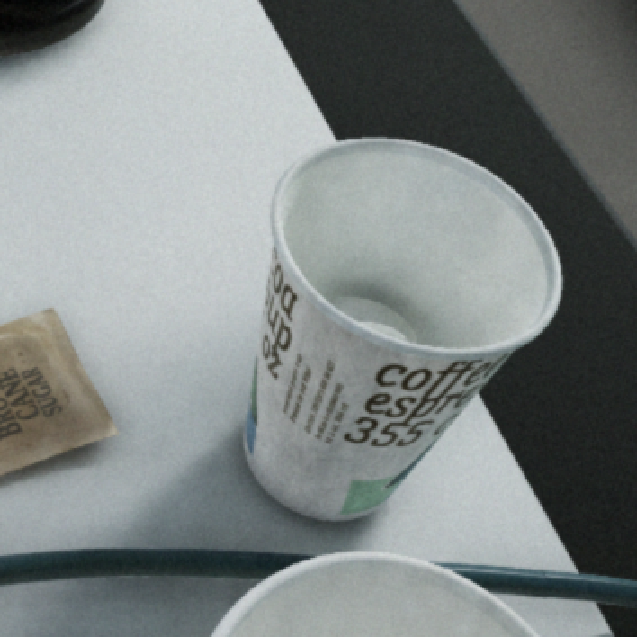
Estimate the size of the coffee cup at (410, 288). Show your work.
Physical size ≈ 12.0 cm
Edge pixels: (386, 499), (428, 144)
Size in pixels = √((428 − 386)² + (499 − 144)²) = 357 px
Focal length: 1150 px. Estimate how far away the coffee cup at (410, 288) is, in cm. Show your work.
Depth = focal length × physical size ÷ size in pixels = 1150 × 12.0 ÷ 357 = 38.7 cm
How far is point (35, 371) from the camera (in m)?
0.414
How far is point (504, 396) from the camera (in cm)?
158.9
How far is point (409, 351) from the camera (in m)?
0.307
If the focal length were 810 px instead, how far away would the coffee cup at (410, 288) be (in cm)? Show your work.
Depth = focal length × physical size ÷ size in pixels = 810 × 12.0 ÷ 357 = 27.2 cm
